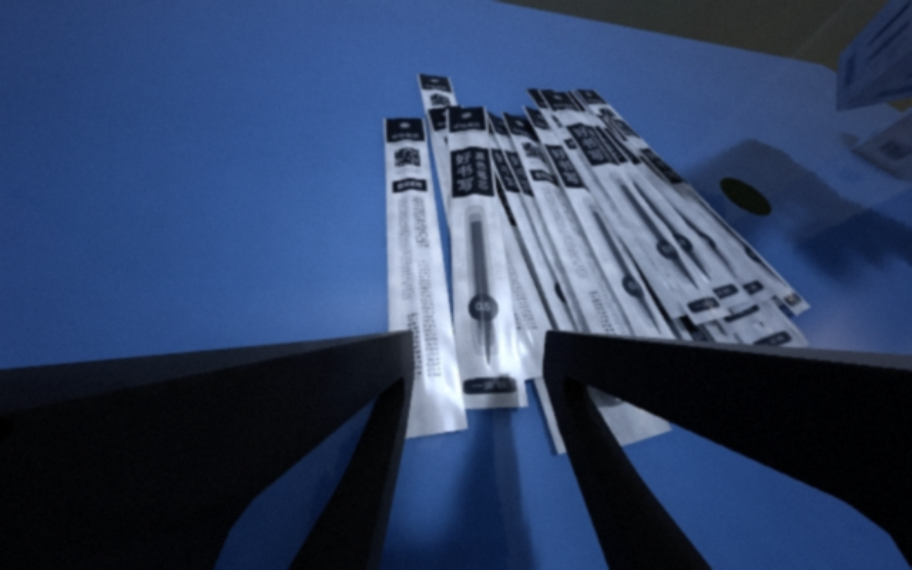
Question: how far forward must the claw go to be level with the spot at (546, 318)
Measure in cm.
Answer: 3.5

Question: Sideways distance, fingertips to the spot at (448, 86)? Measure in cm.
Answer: left: 1.3

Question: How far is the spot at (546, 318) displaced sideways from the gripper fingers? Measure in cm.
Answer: right: 3.1

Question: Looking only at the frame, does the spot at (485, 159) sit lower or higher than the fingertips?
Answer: higher

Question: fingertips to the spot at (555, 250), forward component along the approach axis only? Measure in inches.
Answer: 2.3

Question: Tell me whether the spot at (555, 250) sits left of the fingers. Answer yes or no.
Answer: no

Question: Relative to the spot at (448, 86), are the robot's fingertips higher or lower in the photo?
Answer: lower

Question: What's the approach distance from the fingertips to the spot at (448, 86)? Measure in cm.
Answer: 16.6

